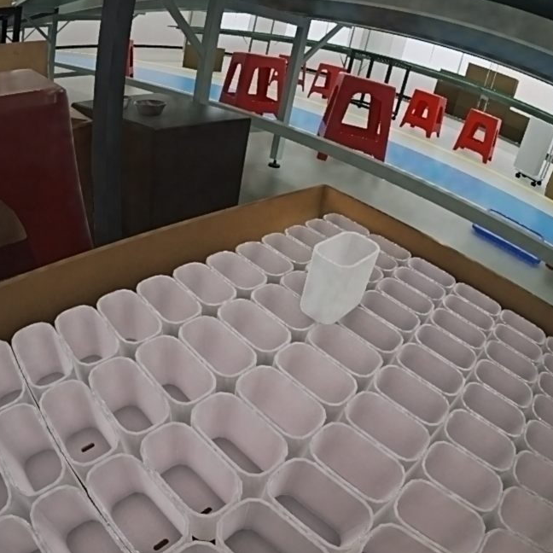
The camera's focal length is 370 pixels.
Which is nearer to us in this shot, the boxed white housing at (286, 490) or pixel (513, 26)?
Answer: the boxed white housing at (286, 490)
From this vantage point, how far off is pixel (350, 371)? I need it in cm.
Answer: around 19.4 cm
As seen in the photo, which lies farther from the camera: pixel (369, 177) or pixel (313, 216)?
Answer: pixel (369, 177)
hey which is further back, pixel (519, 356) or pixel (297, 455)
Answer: pixel (519, 356)
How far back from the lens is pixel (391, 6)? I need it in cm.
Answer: around 61.4 cm
